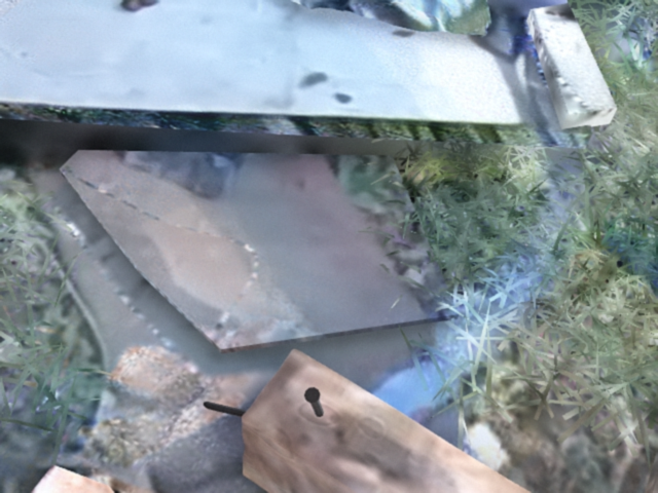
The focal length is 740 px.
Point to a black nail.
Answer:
(311,395)

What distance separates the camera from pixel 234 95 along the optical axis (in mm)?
384

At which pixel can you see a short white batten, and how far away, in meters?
[569,55], 0.393 meters

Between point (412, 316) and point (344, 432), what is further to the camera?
point (412, 316)

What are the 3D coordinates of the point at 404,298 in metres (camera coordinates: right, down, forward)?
(0.038, 0.026, 0.368)

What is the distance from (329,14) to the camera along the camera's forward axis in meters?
0.425

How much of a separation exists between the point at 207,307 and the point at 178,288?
0.019m

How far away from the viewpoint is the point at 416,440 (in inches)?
10.96

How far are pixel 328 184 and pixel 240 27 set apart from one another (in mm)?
104

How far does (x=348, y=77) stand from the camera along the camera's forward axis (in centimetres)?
39.3

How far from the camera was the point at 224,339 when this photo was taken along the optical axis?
35.7 centimetres

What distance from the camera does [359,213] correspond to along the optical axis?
39.5 cm

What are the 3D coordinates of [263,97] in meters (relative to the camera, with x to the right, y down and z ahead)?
(-0.034, -0.078, 0.383)

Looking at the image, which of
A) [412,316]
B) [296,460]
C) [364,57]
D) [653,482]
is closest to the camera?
[296,460]

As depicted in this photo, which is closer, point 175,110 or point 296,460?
point 296,460

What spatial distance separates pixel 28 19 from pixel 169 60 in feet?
0.290

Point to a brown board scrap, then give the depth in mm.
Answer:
(261, 227), 390 mm

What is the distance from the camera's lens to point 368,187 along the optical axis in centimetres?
40.4

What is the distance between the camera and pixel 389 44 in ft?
1.344

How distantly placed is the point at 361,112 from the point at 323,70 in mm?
38
